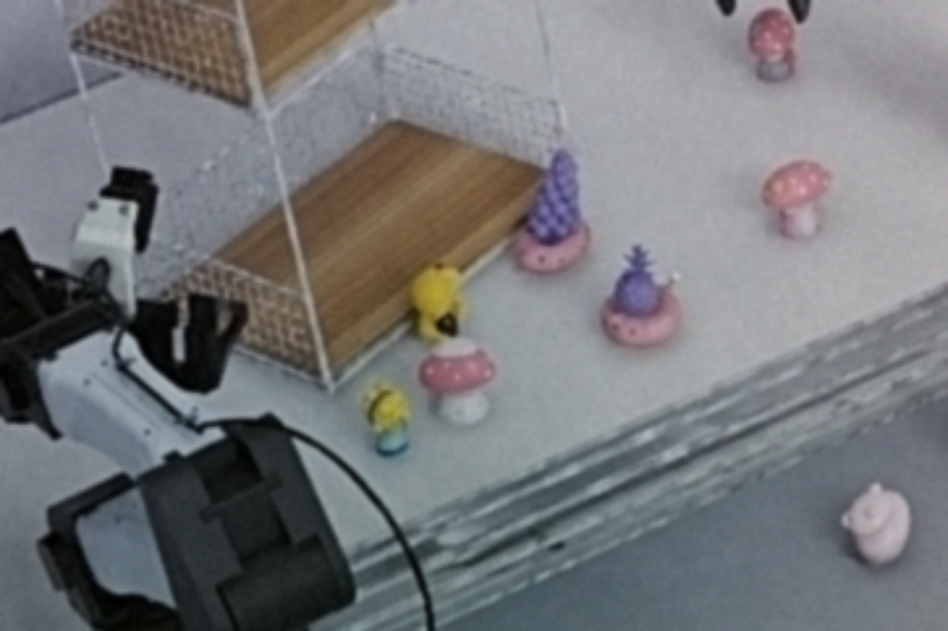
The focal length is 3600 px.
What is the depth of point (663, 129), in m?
2.857
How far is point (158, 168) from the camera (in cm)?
293.9
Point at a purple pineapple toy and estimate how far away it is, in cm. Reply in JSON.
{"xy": [653, 323], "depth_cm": 262.5}
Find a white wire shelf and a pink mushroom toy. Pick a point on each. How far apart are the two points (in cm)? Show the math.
White wire shelf: at (367, 200), depth ≈ 282.3 cm
Pink mushroom toy: at (802, 184), depth ≈ 267.9 cm
Offset across the image ≈ 32.7 cm
Depth offset = 282.3 - 267.9 = 14.4 cm
Total distance = √(offset across the image² + depth offset²) = √(32.7² + 14.4²) = 35.7 cm
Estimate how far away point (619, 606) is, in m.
2.424
